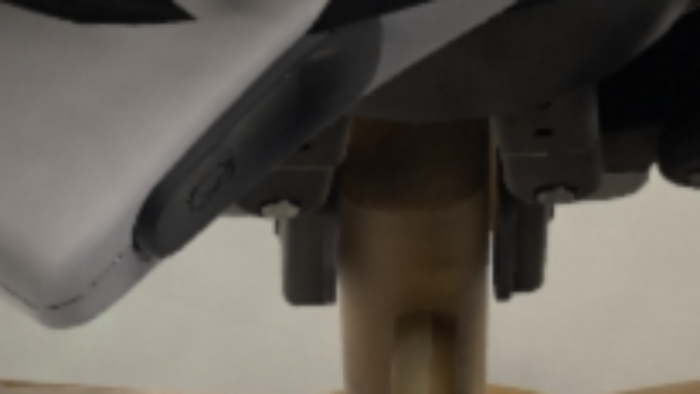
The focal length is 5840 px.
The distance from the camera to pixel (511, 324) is one hundred eleven centimetres.
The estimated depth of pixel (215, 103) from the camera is fifty-five centimetres.
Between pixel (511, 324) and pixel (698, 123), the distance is forty-one centimetres.
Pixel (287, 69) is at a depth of fifty-five centimetres.
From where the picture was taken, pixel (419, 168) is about seventy-three centimetres away.
